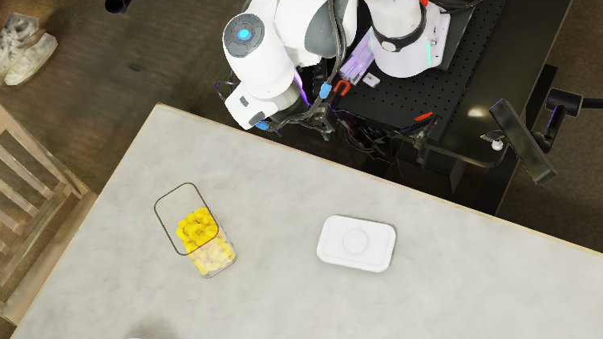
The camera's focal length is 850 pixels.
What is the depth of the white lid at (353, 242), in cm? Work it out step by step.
Physical size: about 16.0 cm
Opposite edges: (320, 236), (392, 250)
Size in pixels = sqrt((392 - 320)^2 + (250 - 236)^2) = 73 px
Depth = focal length * physical size / size in pixels = 850 * 16.0 / 73 = 186.3 cm
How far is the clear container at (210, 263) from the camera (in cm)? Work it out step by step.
Physical size: about 21.0 cm
Opposite edges: (169, 191), (218, 273)
Size in pixels = sqrt((218 - 169)^2 + (273 - 191)^2) = 96 px
Depth = focal length * physical size / size in pixels = 850 * 21.0 / 96 = 185.9 cm
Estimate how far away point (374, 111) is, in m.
2.003
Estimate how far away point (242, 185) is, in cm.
197.4
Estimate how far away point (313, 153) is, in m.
2.859
